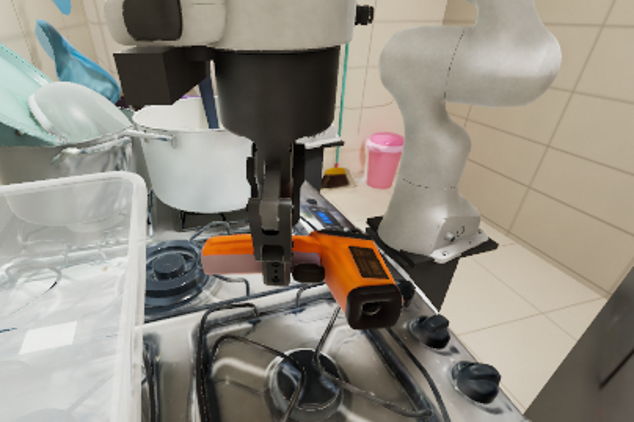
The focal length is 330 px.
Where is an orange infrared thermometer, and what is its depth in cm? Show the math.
Pixel: (330, 261)
Edge pixels: (318, 230), (370, 329)
Size in pixels = √((370 − 318)² + (329 − 230)²) = 112 px
Actual size ≈ 8.7 cm
Distance from the camera = focal length × actual size / size in pixels = 330 × 8.7 / 112 = 25.6 cm
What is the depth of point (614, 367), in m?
0.81
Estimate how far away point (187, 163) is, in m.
0.54
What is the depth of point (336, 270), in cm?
24.5
